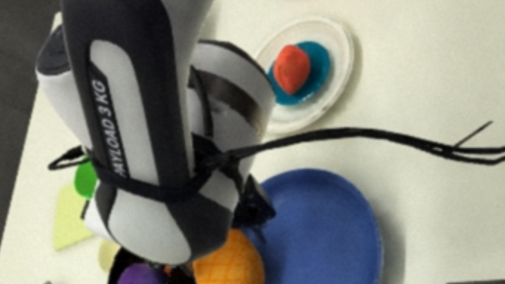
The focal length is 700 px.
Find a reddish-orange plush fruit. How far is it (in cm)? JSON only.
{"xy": [286, 67], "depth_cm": 90.2}
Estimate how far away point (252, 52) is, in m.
1.024
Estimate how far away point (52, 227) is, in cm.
113.0
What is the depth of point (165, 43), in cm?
36.8
